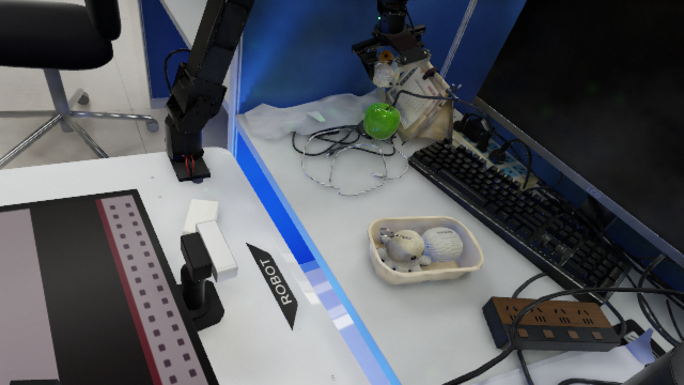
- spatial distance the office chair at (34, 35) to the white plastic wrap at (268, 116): 105.5 centimetres.
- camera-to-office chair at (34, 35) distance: 127.9 centimetres.
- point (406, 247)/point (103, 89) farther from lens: Point (103, 89).
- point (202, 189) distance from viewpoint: 64.1 centimetres.
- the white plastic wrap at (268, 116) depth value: 81.3 centimetres.
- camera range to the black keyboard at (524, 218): 71.3 centimetres.
